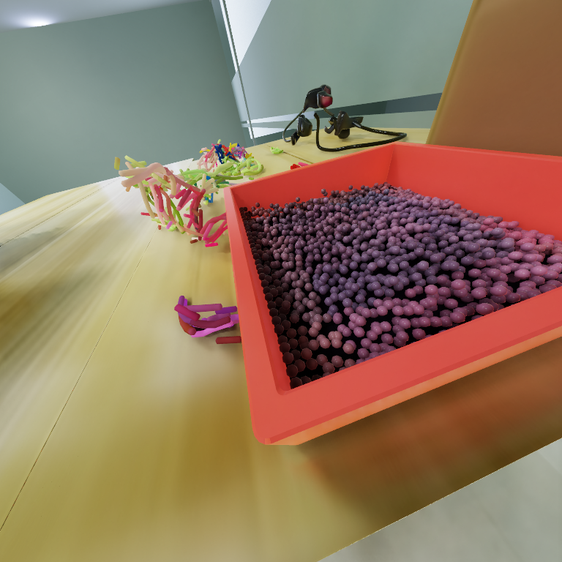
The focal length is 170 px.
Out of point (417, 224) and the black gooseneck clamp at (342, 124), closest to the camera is point (417, 224).
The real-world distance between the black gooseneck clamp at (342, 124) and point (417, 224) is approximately 0.650 metres.
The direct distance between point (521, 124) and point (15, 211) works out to 1.458 metres.
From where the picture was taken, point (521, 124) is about 0.147 metres away.
